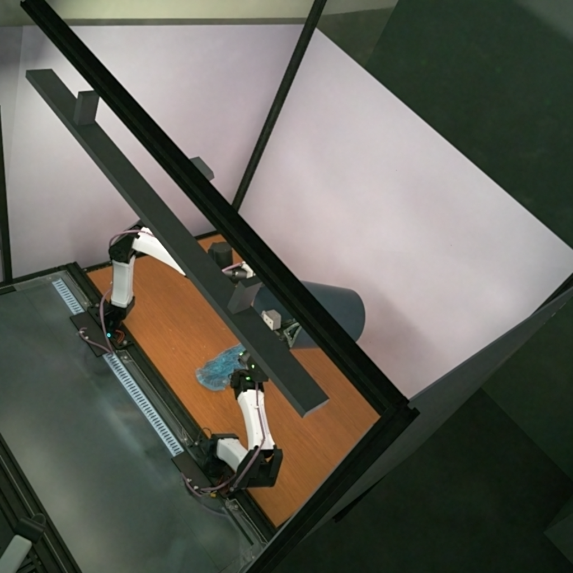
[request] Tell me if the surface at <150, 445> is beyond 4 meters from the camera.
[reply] no
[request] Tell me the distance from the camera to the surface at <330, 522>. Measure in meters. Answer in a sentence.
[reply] I'd say 2.89 meters.
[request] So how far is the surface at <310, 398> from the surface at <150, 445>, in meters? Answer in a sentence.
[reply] My estimate is 0.97 meters.
